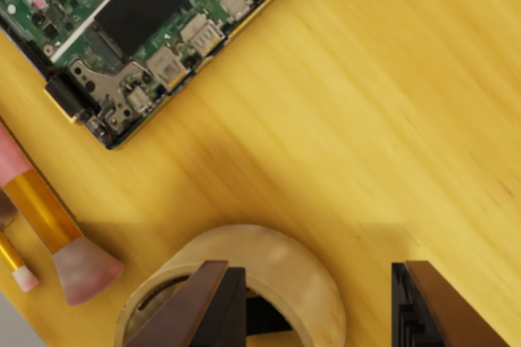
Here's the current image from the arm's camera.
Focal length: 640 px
1. The gripper must shift which way to line up with the large pink brush at pixel column 80, row 253, left or right? Format: JSON
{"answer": "left"}
2. How much more forward travel do the fingers need to be level with the large pink brush at pixel column 80, row 253, in meters? Format: JSON
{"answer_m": 0.175}
3. Tool frame: pixel column 447, row 27's up/down offset from the tool axis, in meters? Format: JSON Positive means down.
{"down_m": -0.068}
